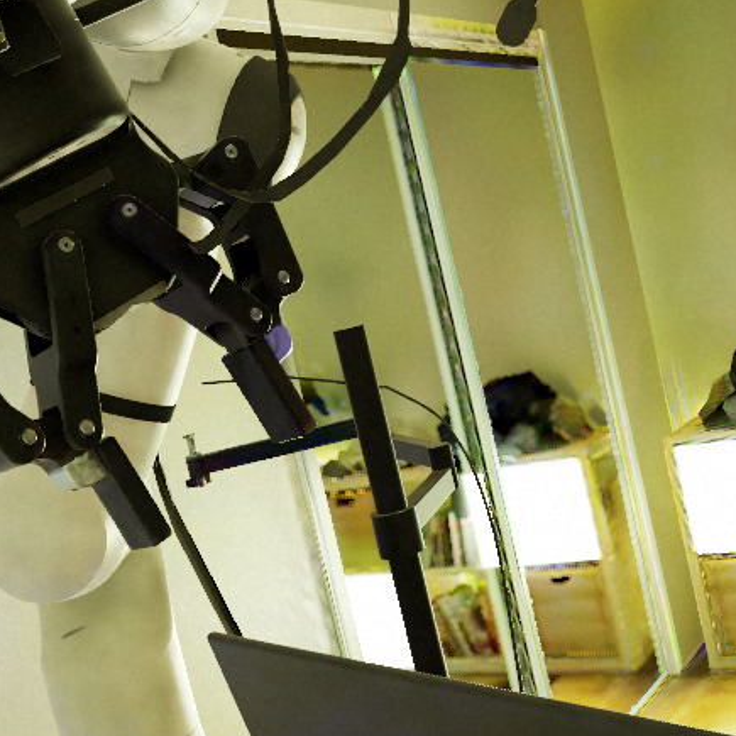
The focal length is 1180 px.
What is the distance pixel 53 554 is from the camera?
811mm

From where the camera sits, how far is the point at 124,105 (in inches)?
15.06

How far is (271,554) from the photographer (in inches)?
88.26

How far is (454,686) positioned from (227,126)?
485mm

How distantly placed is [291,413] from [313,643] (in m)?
1.965

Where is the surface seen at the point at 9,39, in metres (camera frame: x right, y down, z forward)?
(-0.105, -0.096, 0.348)

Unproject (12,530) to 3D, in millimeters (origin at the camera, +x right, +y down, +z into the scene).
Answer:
(-245, 112, 810)

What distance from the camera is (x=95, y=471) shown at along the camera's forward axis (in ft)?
1.221

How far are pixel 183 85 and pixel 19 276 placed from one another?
1.472ft

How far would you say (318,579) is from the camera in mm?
2350

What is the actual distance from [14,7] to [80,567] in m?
0.540

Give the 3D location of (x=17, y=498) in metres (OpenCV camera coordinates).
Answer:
(-0.244, 0.091, 0.817)

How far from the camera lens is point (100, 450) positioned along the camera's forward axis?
1.220 ft

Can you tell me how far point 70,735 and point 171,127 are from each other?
18.49 inches

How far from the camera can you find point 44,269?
0.370 metres

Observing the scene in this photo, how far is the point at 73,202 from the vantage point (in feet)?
1.254

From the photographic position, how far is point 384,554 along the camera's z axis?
1056 mm
